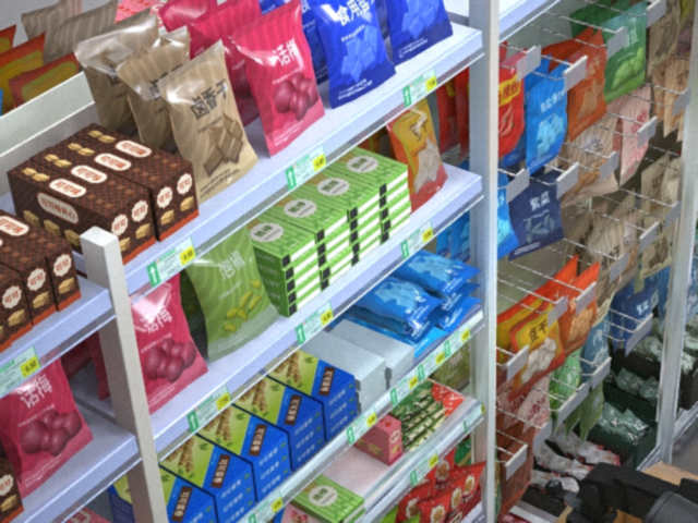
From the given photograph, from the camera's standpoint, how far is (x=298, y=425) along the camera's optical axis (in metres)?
2.41

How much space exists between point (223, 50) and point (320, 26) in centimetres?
20.6

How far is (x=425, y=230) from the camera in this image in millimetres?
2527

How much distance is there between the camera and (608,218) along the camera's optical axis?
345.6 centimetres

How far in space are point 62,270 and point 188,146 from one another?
0.28 metres

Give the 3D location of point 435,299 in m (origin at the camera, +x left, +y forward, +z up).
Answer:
(-0.160, 2.681, -0.069)

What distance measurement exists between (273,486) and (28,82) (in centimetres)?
76.5

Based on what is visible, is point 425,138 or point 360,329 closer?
point 425,138

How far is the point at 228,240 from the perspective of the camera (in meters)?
2.21

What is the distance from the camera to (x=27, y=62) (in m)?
2.37

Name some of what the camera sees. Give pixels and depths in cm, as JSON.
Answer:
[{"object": "blue bag", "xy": [411, 295], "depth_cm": 266.3}, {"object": "blue green box", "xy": [273, 398], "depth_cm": 246.4}]

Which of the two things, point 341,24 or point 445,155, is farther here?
point 445,155

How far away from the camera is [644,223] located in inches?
138.99

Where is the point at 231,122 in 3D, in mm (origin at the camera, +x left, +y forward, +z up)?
(166, 2069, 197)

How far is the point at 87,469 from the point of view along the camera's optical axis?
2014mm

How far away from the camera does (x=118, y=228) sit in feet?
6.30

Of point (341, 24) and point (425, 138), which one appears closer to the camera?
point (341, 24)

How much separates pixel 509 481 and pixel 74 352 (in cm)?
139.8
